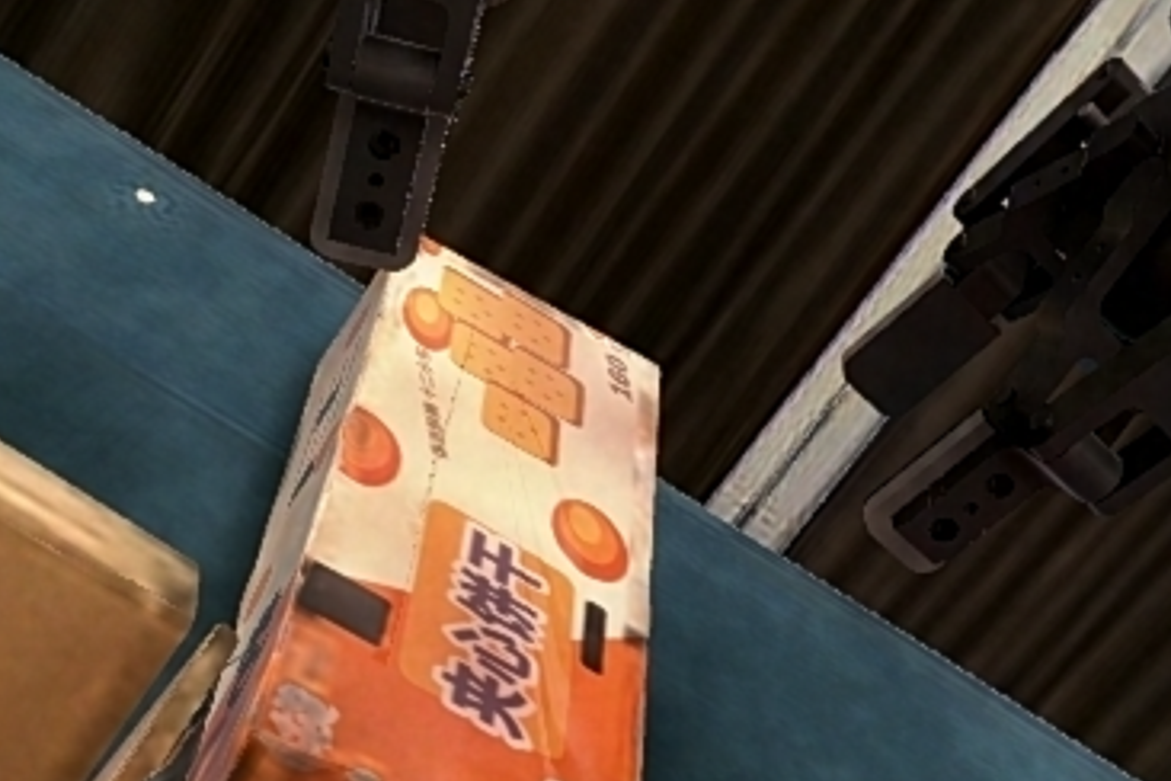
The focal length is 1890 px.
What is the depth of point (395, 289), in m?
0.51
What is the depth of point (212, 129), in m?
0.87
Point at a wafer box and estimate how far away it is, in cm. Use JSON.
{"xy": [465, 705], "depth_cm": 39.2}
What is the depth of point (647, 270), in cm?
94.7
